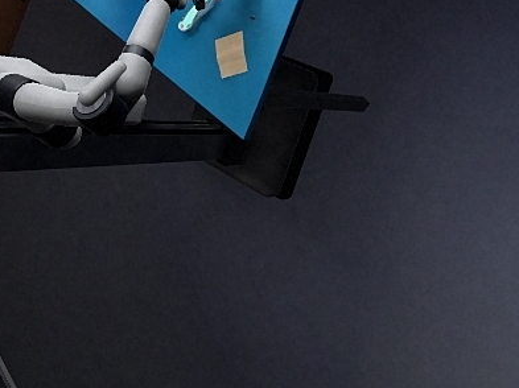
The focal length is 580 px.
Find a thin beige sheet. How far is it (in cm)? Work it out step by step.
Location: (225, 57)
Endpoints: (228, 35), (233, 74)
Apparent size = sqrt((233 - 228)^2 + (74 - 35)^2) = 39 px
True size: about 9.8 cm
Depth = focal length * true size / apparent size = 580 * 9.8 / 39 = 145.7 cm
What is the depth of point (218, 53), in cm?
144.4
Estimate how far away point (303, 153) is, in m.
2.06
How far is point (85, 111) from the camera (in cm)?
106.6
